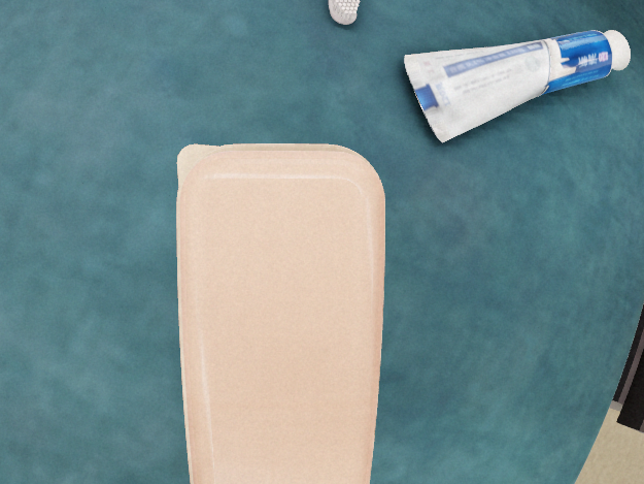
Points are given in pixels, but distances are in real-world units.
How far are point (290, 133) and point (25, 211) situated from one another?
155 millimetres

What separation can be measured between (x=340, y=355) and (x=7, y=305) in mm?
205

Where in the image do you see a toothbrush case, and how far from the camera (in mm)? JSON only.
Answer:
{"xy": [253, 422], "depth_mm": 83}

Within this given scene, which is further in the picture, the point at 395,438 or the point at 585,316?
the point at 585,316

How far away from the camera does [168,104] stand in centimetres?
21.2

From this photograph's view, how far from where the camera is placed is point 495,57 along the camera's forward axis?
9.07 inches

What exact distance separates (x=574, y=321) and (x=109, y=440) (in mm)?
305

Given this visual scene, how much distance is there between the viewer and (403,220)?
0.772 feet

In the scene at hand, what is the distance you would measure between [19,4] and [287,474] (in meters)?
0.297

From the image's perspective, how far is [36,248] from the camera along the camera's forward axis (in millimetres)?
193

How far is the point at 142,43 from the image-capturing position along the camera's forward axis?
0.210 metres

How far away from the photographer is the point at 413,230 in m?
0.236

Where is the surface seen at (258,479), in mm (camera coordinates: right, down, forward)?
(-13, 53, 84)

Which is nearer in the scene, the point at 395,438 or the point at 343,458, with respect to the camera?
the point at 343,458

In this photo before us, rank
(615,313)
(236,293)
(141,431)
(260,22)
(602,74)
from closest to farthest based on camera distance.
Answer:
(236,293), (141,431), (260,22), (602,74), (615,313)

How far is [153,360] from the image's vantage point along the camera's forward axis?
8.04 inches

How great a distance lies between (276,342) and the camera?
83 mm

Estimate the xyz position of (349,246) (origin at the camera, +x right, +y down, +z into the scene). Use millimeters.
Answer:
(5, 1, 83)
